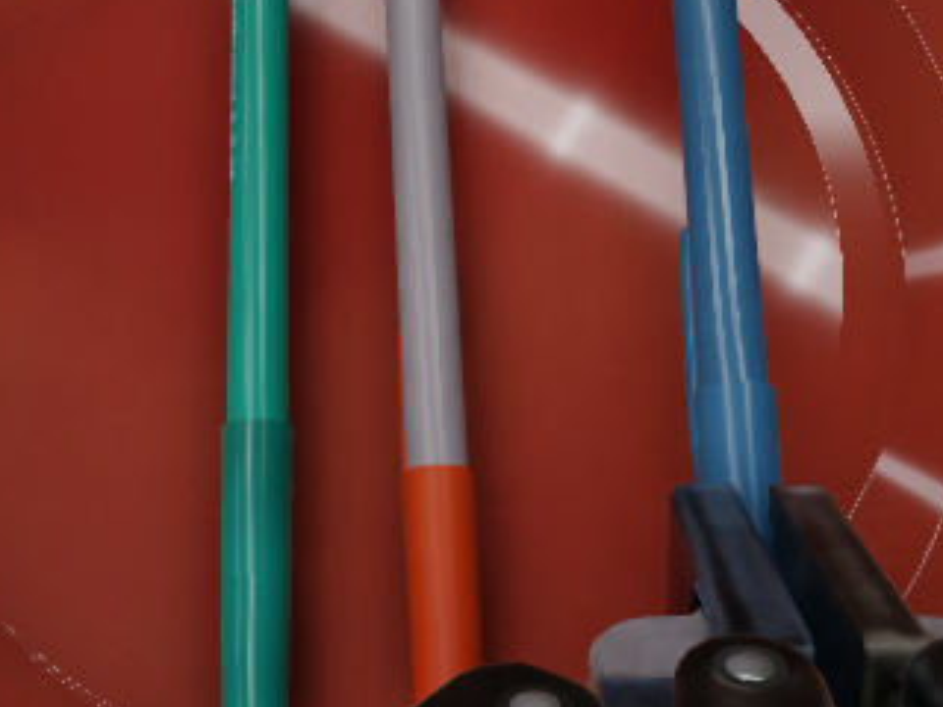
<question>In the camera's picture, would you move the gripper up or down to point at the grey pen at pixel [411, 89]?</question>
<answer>Judging by the wrist camera, the tool tip reaches alignment with the grey pen at pixel [411, 89] by moving up.</answer>
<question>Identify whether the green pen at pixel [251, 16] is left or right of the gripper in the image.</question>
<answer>Horizontally, the green pen at pixel [251, 16] is offset from the gripper to the left.</answer>
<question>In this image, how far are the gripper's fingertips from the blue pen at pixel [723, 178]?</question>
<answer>The blue pen at pixel [723, 178] lies roughly 4.5cm from the fingertips.</answer>
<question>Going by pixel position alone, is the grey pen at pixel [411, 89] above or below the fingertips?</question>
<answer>The grey pen at pixel [411, 89] appears above the fingertips in the camera image.</answer>
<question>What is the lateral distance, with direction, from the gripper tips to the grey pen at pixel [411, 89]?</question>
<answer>The lateral move that lines the hand up with the grey pen at pixel [411, 89] is 3.7cm to the left.</answer>
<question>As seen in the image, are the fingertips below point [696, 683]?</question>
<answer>No.</answer>
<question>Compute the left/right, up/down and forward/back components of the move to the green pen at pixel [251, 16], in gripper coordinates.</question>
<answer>In the gripper's own frame, the offset from the fingertips to the green pen at pixel [251, 16] is 5.9cm to the left, 5.3cm up and 6.6cm forward.</answer>
